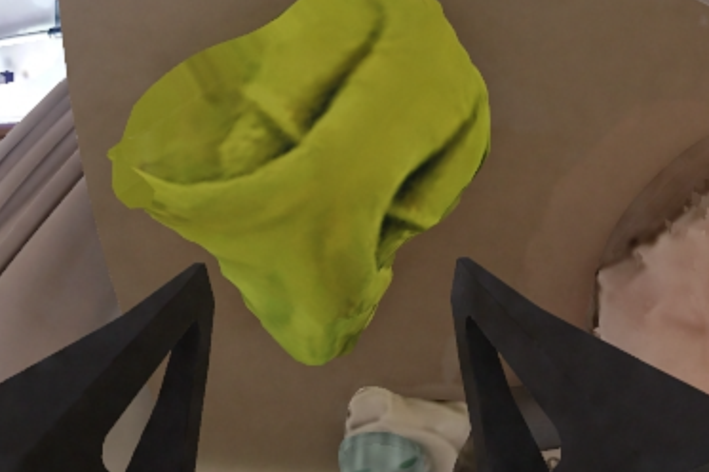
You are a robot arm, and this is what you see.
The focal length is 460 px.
1. The green cloth at <308, 227> sideways from the fingers: how far? Reply in plain English.
The off-center distance of the green cloth at <308, 227> from the gripper centerline is 0.8 cm left.
2. How far in the gripper's pointing direction does point <422, 434> lie beyond the fingertips? Reply in plain English.
In the gripper's forward direction, the gap from the tips to point <422, 434> measures 6.3 cm.
3. Camera view: point <422, 434> left or right of the gripper? Reply in plain English.
To grasp point <422, 434>, the jaws have to slide right.
4. How far left or right should I steer the arm to line up with point <344, 137>? Reply in plain English.
Relative to the jaws, the side-to-side position of point <344, 137> is 0.4 cm right.
5. how much further forward from the jaw tips to the green cloth at <308, 227>
Reply in plain English.
The forward offset of the green cloth at <308, 227> from the gripper's fingertips along the tool axis is 4.3 cm.
